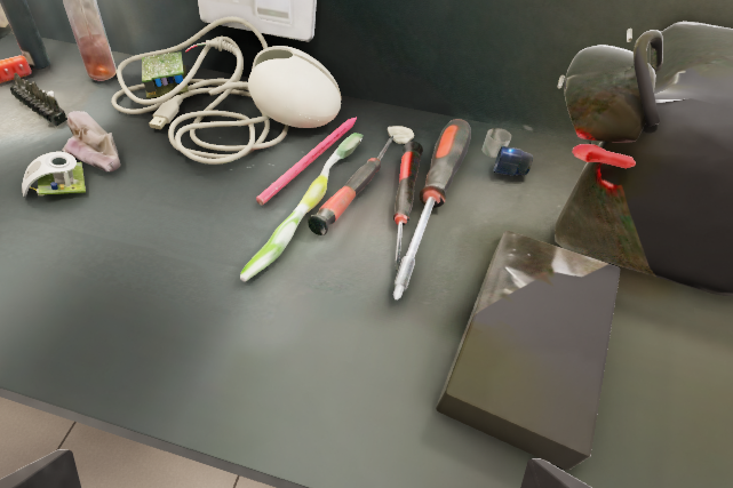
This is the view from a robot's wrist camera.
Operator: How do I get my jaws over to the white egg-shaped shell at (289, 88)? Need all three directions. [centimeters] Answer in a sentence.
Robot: 1.7 centimetres left, 8.4 centimetres up and 37.1 centimetres forward to get there.
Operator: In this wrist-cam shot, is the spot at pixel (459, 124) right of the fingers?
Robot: yes
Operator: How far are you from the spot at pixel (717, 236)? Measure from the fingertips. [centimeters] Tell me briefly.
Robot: Around 34.7 centimetres, I'd say.
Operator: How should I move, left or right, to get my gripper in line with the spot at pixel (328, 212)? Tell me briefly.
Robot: Should be right.
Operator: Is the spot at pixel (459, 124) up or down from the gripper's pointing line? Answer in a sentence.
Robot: For pointing at the spot at pixel (459, 124), the required vertical shift in the gripper's own frame is up.
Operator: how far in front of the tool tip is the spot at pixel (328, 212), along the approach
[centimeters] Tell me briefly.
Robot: 28.5 centimetres forward.
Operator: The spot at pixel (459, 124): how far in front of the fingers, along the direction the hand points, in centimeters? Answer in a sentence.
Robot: I'd say 37.0 centimetres.
